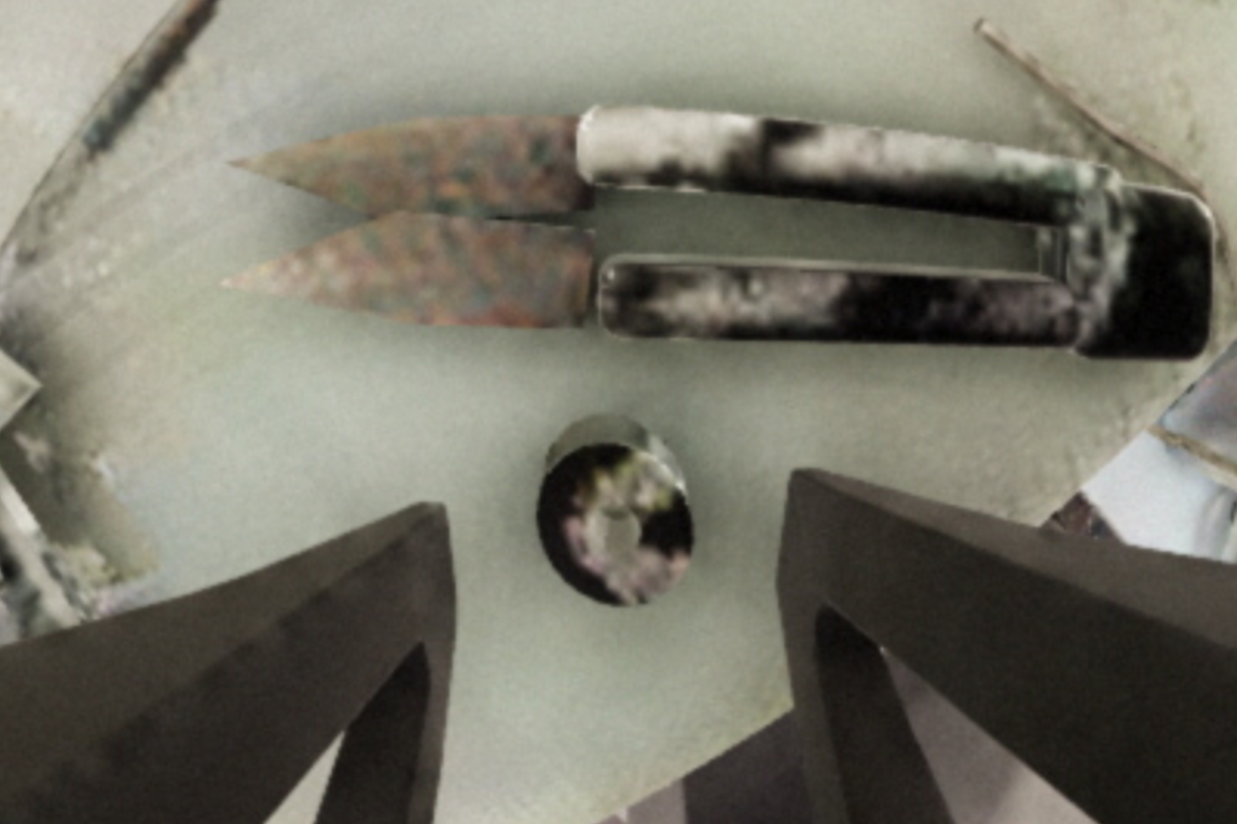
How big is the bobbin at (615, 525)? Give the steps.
Physical size ≈ 2.0 cm
Edge pixels: (615, 412), (615, 606)
Apparent size = 606 − 412 = 194 px
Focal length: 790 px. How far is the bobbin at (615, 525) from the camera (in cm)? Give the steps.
Depth = focal length × physical size / apparent size = 790 × 2.0 / 194 = 8.1 cm
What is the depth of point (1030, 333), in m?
0.070
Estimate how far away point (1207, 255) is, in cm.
6.7
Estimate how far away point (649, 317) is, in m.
0.070
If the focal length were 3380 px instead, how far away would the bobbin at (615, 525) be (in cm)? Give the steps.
Depth = focal length × physical size / apparent size = 3380 × 2.0 / 194 = 34.8 cm
